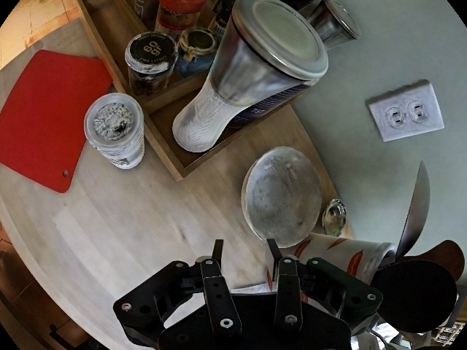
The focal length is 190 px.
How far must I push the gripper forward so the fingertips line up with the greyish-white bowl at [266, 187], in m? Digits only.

0.137

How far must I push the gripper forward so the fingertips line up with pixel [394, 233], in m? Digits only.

0.141

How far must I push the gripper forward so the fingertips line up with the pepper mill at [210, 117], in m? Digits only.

0.014

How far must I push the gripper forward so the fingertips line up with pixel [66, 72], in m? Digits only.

0.032

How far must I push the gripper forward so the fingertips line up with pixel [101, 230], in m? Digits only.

0.030

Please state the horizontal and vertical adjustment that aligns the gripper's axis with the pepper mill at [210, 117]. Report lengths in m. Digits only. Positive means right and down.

(-0.031, -0.117)

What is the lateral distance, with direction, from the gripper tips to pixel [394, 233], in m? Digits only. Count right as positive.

0.357

